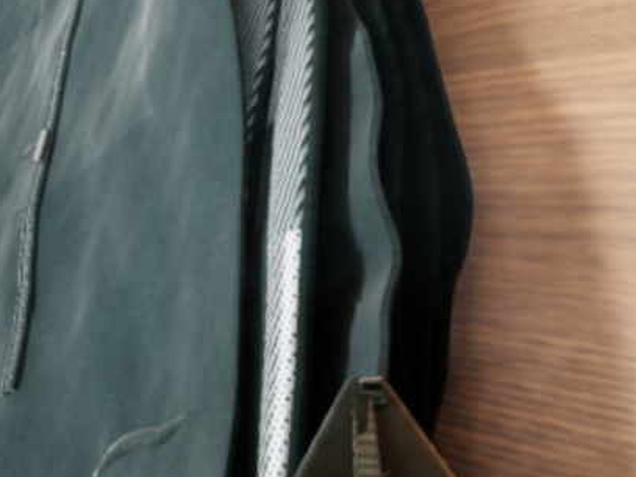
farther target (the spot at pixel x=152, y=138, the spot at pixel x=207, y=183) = The spot at pixel x=152, y=138
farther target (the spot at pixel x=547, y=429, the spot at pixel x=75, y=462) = The spot at pixel x=75, y=462
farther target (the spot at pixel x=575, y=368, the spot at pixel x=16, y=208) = The spot at pixel x=16, y=208
